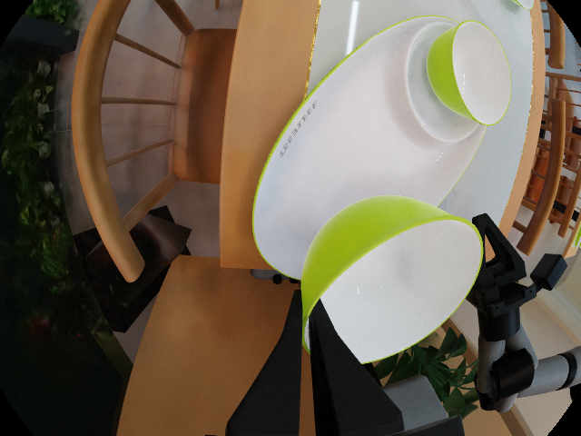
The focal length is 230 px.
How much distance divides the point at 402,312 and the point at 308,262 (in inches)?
3.79

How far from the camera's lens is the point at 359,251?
83 mm

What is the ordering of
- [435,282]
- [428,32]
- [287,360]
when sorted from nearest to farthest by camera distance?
[287,360] → [435,282] → [428,32]

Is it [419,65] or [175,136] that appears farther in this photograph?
[175,136]

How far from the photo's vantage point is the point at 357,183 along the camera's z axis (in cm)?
24.4

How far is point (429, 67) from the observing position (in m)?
0.172

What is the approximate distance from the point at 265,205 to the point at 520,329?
1.091ft

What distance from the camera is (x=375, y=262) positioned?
0.166 m

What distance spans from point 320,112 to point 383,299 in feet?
0.571

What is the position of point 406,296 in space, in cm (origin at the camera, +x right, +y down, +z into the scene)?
(8.9, 6.1, 15.7)

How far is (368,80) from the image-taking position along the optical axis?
19.6 centimetres

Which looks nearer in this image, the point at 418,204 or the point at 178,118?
the point at 418,204

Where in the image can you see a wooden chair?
(545, 207)

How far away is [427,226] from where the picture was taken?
0.138 meters

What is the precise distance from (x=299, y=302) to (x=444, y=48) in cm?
24.1

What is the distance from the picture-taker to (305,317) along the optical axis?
93 mm

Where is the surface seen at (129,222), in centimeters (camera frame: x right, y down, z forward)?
(-23.5, 0.7, 28.2)

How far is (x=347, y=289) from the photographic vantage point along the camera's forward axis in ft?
0.553
